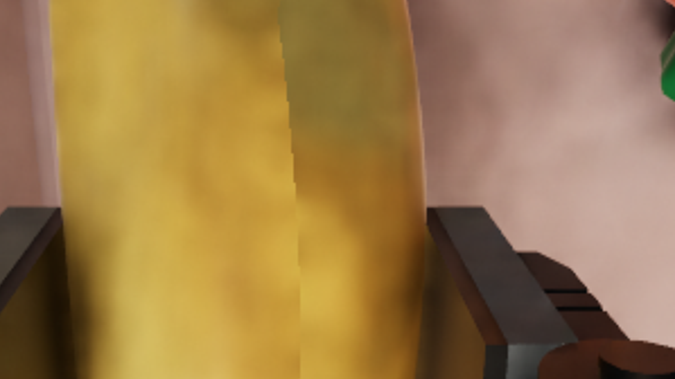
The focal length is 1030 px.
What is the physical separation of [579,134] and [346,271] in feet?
0.178

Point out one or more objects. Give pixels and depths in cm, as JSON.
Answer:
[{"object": "yellow toy", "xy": [202, 238], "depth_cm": 8.3}]

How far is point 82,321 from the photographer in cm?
9.5

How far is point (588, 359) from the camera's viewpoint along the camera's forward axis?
6.7 centimetres

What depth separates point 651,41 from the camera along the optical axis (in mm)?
129

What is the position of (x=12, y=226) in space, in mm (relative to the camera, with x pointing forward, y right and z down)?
(95, -30, 3)

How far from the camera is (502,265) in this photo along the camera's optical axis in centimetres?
8.7

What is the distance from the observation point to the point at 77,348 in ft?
0.321

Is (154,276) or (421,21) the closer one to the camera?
(154,276)

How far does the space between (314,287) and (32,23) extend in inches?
2.34

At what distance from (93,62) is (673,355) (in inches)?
1.99

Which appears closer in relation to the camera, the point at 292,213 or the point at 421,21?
the point at 292,213

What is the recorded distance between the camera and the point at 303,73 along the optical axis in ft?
0.273

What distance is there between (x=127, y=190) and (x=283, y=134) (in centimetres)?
1.4

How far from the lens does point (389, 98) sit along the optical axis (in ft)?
0.291

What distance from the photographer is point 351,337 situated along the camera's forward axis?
0.091 m

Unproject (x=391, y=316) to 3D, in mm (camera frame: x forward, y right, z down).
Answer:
(93, 5, 12)
